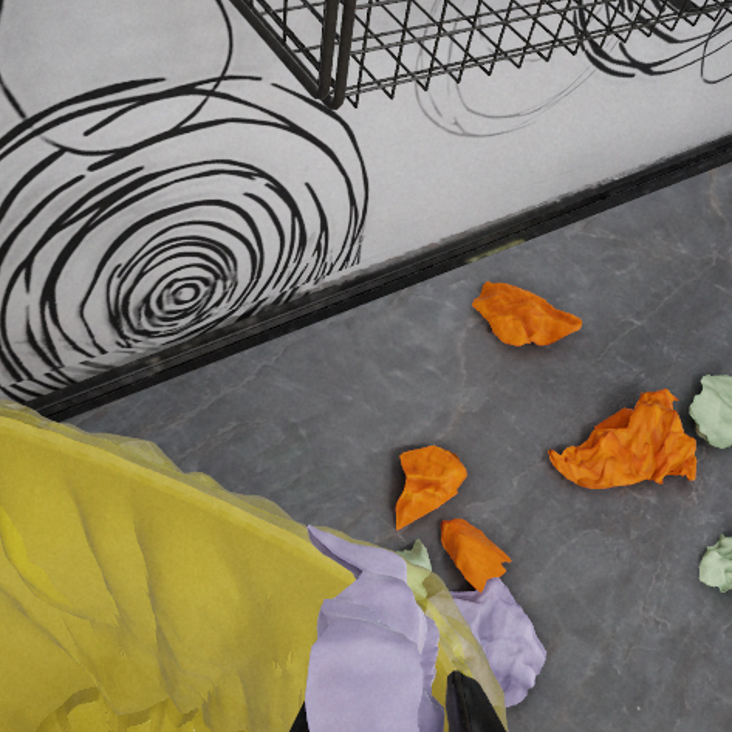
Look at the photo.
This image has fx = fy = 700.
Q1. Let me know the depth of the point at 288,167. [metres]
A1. Its depth is about 0.488 m.

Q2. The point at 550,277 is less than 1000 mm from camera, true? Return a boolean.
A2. True

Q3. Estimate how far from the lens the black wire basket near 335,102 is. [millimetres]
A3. 194 mm.

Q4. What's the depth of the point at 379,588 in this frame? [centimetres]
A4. 10.3 cm or so.

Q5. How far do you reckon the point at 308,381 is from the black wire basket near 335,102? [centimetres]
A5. ~33.2 cm

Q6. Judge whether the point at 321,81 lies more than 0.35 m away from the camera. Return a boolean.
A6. False

